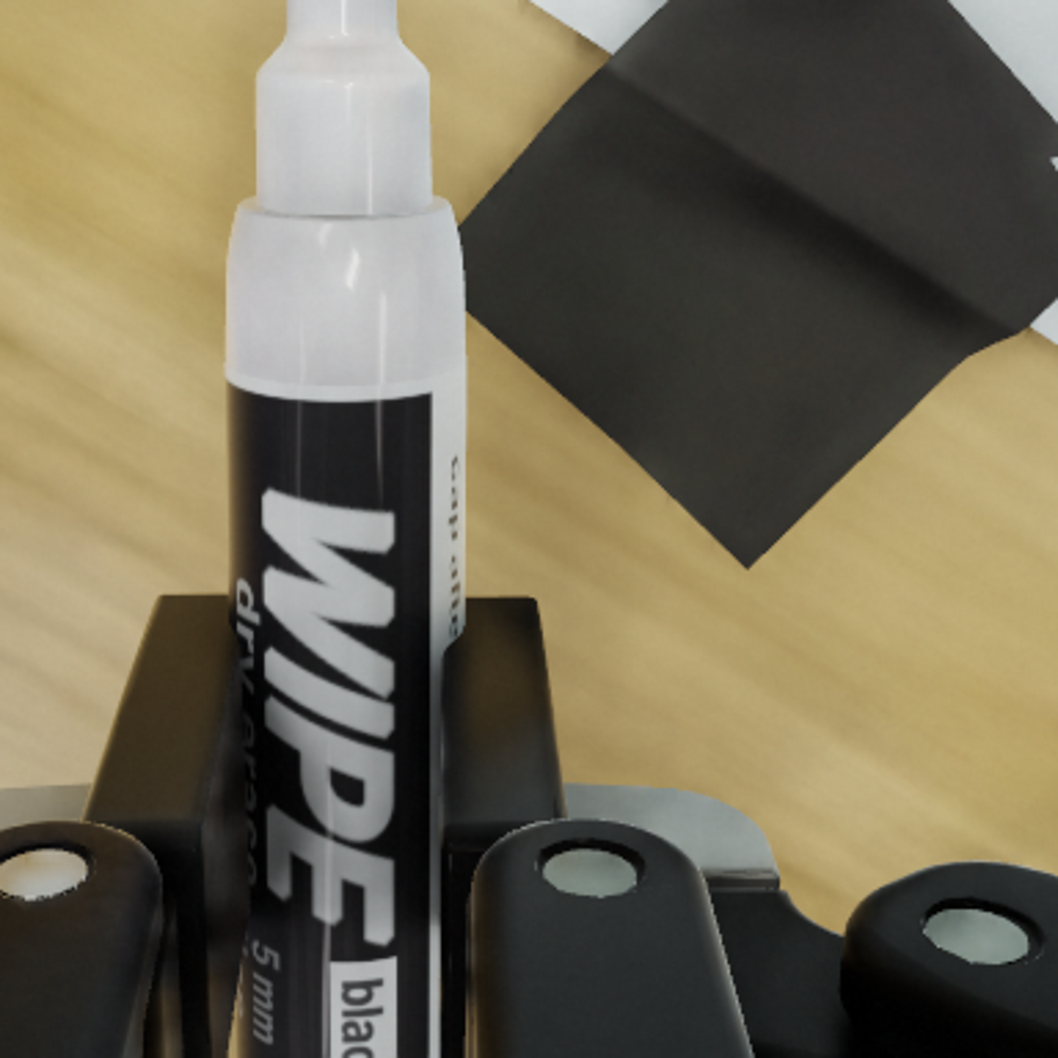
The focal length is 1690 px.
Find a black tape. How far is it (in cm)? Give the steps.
Position in the image: (673, 230)
Opposite edges: (592, 421), (978, 35)
Span in the image = √((978 − 592)² + (421 − 35)²) = 546 px
Real span ≈ 5.2 cm
Depth = focal length × real span / span in the image = 1690 × 5.2 / 546 = 16.1 cm
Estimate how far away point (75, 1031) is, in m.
0.073
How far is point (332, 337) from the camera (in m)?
0.108
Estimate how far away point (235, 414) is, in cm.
11.4
